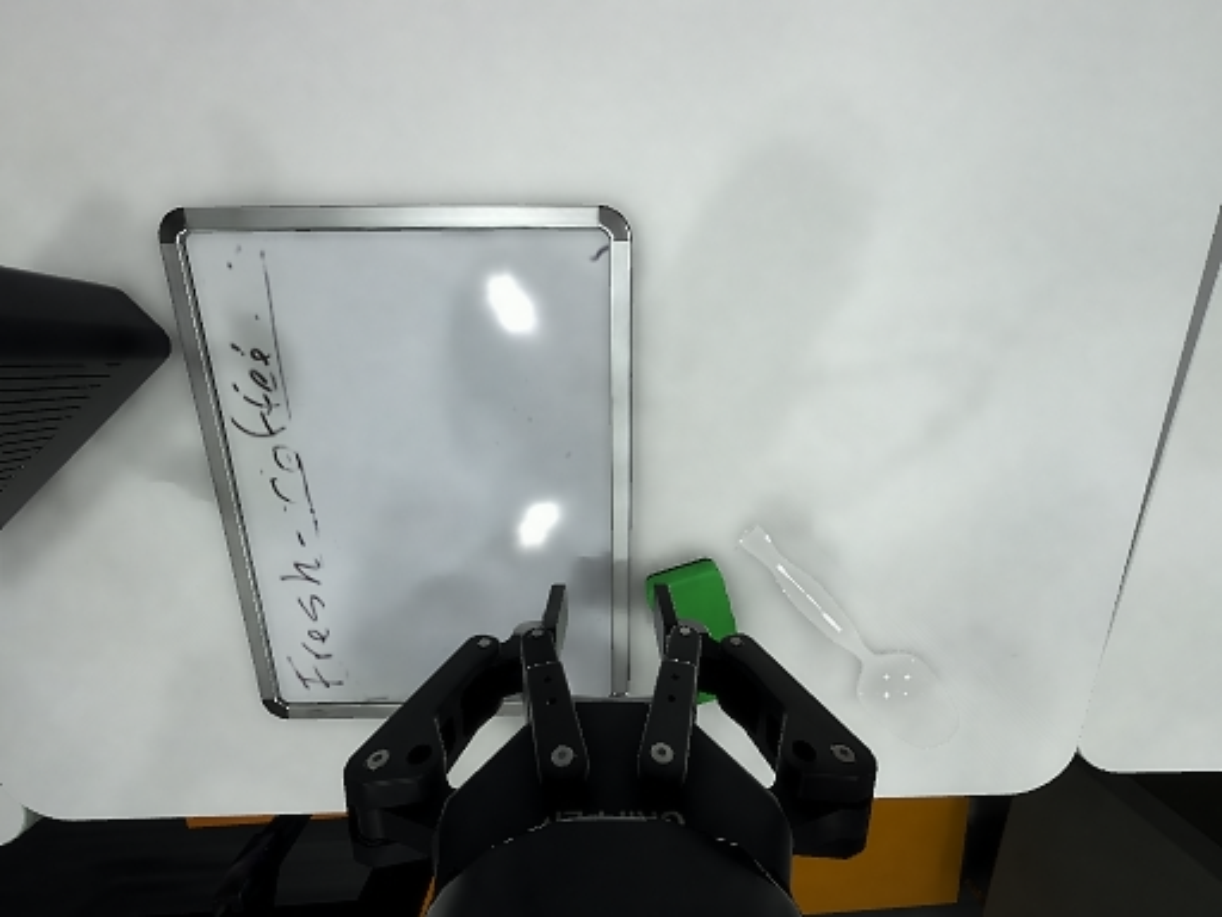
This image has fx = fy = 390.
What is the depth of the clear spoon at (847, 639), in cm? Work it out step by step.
Actual size ≈ 21.7 cm
Edge pixels: (742, 533), (949, 741)
Apparent size = √((949 - 742)² + (741 - 533)²) = 293 px
Distance from the camera = focal length × actual size / apparent size = 390 × 21.7 / 293 = 28.9 cm
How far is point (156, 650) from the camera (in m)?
0.31
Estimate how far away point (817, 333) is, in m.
0.26
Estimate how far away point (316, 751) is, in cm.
32.7
